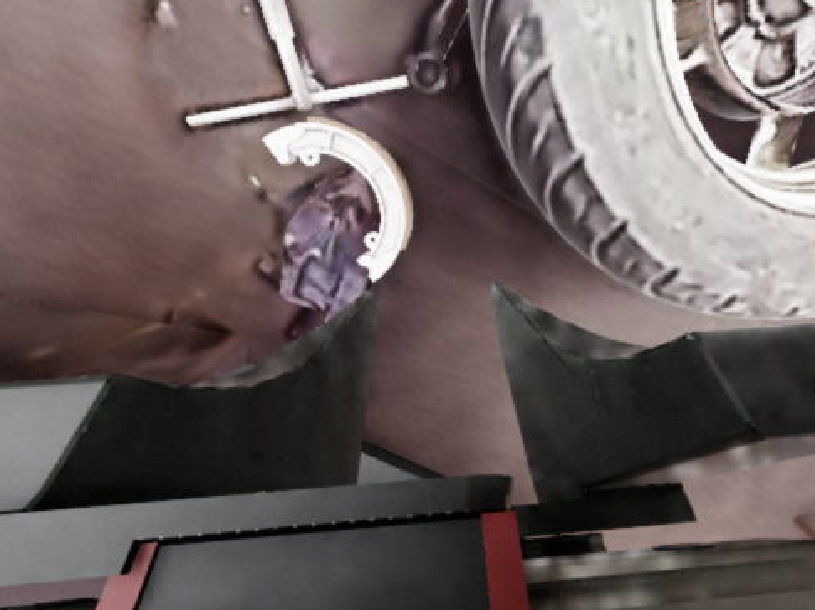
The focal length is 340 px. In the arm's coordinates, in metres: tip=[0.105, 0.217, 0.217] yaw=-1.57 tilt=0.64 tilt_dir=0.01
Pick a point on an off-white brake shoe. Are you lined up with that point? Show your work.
Off-white brake shoe: pixel (332, 141)
Going straight down, the gripper lands at: (435, 231)
Gap right in the picture ≈ -0.066 m
Gap up in the picture ≈ 0.070 m
Picture right, in the arm's axes = (cos(yaw), sin(yaw)) = (cos(-1.57), sin(-1.57)) = (0.001, -1.000)
Picture up, in the arm's axes = (-sin(yaw), cos(yaw)) = (1.000, 0.001)
Move = gap right * picture right + gap up * picture up = -0.066 * (0.001, -1.000) + 0.070 * (1.000, 0.001) = (0.070, 0.066) m
New position = tip + move = (0.105, 0.217) + (0.070, 0.066) = (0.175, 0.283) m
Distance to move = sqrt(0.070^2 + 0.066^2) = 0.096 m
Lined up (within 0.02 m)? 0.096 >= 0.02, so no
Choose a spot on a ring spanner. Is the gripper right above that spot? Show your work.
Ring spanner: pixel (446, 37)
Going straight down, the gripper lands at: (435, 231)
Gap right in the picture ≈ 0.017 m
Gap up in the picture ≈ 0.132 m
Picture right, in the arm's axes = (cos(yaw), sin(yaw)) = (cos(-1.57), sin(-1.57)) = (0.001, -1.000)
Picture up, in the arm's axes = (-sin(yaw), cos(yaw)) = (1.000, 0.001)
Move = gap right * picture right + gap up * picture up = 0.017 * (0.001, -1.000) + 0.132 * (1.000, 0.001) = (0.132, -0.017) m
New position = tip + move = (0.105, 0.217) + (0.132, -0.017) = (0.237, 0.200) m
Distance to move = sqrt(0.132^2 + (-0.017)^2) = 0.133 m
Lined up (within 0.02 m)? 0.133 >= 0.02, so no
